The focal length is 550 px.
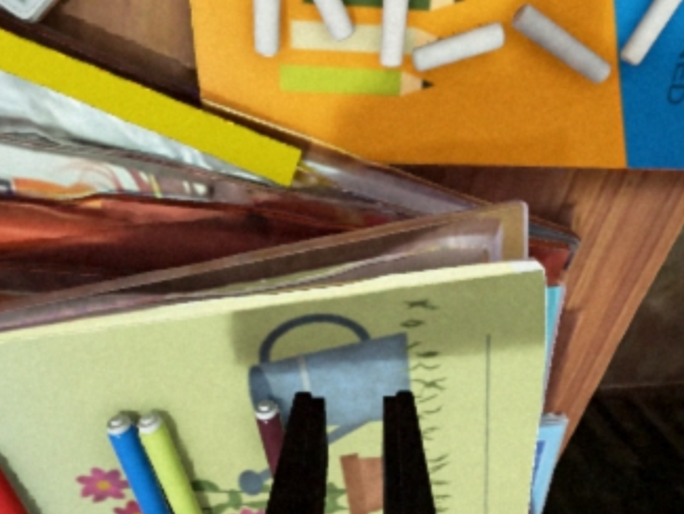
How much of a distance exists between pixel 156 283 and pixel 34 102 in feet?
0.250

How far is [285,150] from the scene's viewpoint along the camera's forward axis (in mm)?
207

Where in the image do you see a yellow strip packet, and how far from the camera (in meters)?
(97, 85), 0.191 meters

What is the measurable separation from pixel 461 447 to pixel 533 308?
0.202ft

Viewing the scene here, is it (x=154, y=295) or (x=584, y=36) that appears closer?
(x=154, y=295)

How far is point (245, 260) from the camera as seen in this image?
0.183m

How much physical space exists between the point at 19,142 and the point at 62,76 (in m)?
0.027

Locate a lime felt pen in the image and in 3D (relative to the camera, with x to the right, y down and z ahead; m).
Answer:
(152, 435), at (-0.057, 0.055, 0.167)

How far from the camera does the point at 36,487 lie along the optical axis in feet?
0.592

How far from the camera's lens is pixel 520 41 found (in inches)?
8.33

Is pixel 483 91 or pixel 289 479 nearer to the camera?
pixel 289 479

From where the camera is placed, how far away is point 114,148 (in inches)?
7.99

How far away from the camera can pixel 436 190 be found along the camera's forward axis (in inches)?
9.13

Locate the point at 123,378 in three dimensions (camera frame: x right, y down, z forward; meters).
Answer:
(-0.065, 0.037, 0.164)

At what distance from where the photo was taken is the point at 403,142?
225 mm

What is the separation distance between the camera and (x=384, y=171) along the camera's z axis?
0.226 meters

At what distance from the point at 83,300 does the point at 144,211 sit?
3.8cm

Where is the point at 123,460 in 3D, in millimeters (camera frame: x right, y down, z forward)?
(-67, 64, 170)

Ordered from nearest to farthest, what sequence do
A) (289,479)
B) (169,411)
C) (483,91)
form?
(289,479) → (169,411) → (483,91)
